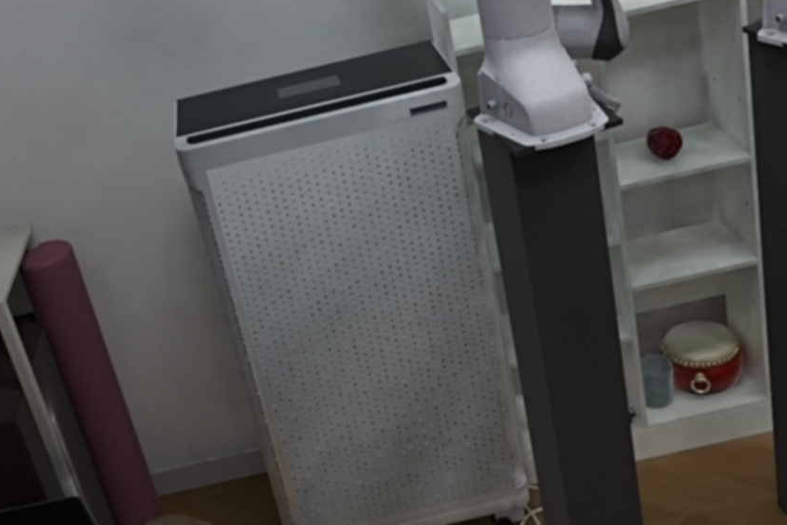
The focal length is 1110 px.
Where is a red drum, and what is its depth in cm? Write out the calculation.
Pixel: (701, 347)
Edge pixels: (669, 358), (741, 358)
Size in the image = 741 - 669 = 72 px
Physical size ≈ 15.9 cm
Depth = focal length · physical size / size in the image = 1110 · 15.9 / 72 = 245.1 cm
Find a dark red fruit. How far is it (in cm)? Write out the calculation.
Pixel: (663, 144)
Edge pixels: (646, 134), (679, 150)
Size in the image = √((679 - 646)² + (150 - 134)²) = 37 px
Physical size ≈ 7.4 cm
Depth = focal length · physical size / size in the image = 1110 · 7.4 / 37 = 222.0 cm
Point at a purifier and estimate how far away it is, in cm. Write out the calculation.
Pixel: (330, 319)
Edge pixels: (226, 322), (491, 278)
Size in the image = √((491 - 226)² + (322 - 278)²) = 269 px
Physical size ≈ 52.4 cm
Depth = focal length · physical size / size in the image = 1110 · 52.4 / 269 = 216.2 cm
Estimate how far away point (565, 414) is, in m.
1.899
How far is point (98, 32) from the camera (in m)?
2.307
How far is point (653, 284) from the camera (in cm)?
232.7
